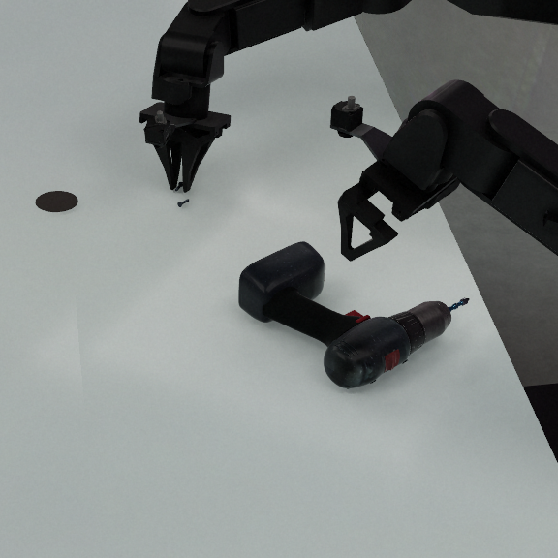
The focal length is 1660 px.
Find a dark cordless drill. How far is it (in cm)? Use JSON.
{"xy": [379, 340], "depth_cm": 179.3}
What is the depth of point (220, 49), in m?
2.072
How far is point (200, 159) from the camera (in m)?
2.136
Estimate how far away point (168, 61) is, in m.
2.063
